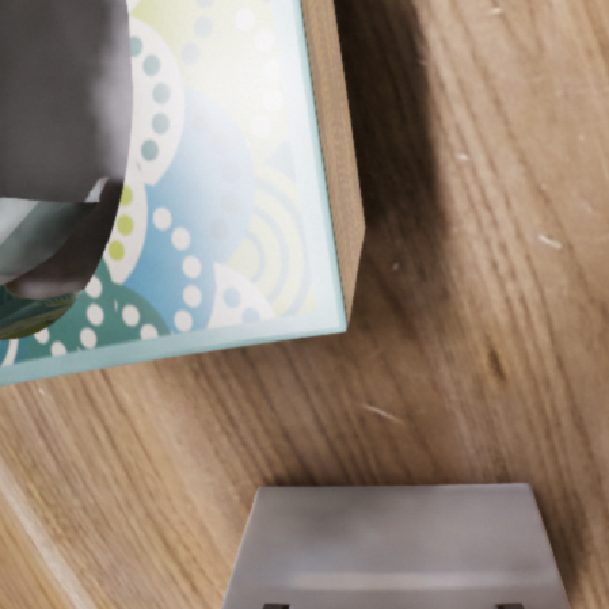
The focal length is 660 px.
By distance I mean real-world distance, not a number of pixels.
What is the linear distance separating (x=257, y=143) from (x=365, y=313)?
14.4cm

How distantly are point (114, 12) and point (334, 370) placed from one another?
0.155m

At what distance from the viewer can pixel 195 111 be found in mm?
97

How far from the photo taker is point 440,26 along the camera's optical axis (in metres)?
0.207

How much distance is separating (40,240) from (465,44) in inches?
6.35

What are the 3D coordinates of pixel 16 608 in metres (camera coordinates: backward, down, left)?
(-0.292, 0.149, 0.154)

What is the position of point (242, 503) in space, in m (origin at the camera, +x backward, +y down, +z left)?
(-0.260, 0.081, 0.027)

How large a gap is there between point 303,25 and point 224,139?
2.1cm

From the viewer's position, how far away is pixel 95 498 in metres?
0.268

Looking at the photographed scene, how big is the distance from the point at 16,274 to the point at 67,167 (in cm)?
2.9

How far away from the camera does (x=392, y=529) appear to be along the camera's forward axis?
22.0 cm

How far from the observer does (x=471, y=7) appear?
20.4 centimetres

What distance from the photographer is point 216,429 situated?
0.829 feet

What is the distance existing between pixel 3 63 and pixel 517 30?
160mm

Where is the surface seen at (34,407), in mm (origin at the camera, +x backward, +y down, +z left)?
(-259, 39, 114)

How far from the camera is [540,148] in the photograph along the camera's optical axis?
0.698 ft

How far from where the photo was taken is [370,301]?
233 millimetres

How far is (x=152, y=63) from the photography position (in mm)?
95
